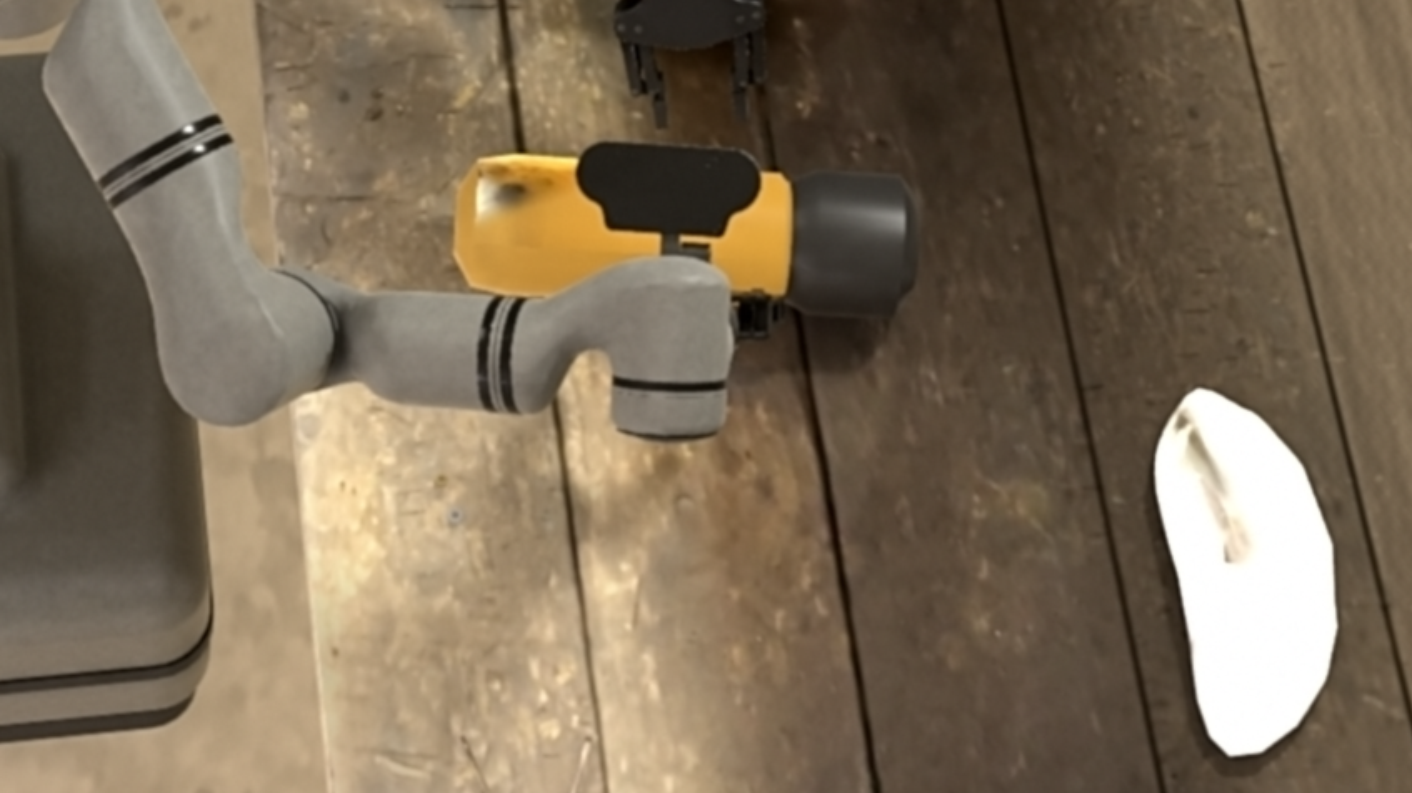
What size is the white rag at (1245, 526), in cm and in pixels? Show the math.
Real size ≈ 21.1 cm
Endpoints: (1220, 396), (1286, 732)
Size in pixels = √((1286 − 1220)² + (732 − 396)²) = 342 px
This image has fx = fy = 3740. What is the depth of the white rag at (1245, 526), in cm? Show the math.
Distance = focal length × real size / size in pixels = 3740 × 21.1 / 342 = 230.7 cm
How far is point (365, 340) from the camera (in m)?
1.86
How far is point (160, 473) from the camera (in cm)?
279.6
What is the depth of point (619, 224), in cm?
196.2
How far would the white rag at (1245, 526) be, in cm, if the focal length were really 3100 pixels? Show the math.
Distance = focal length × real size / size in pixels = 3100 × 21.1 / 342 = 191.3 cm
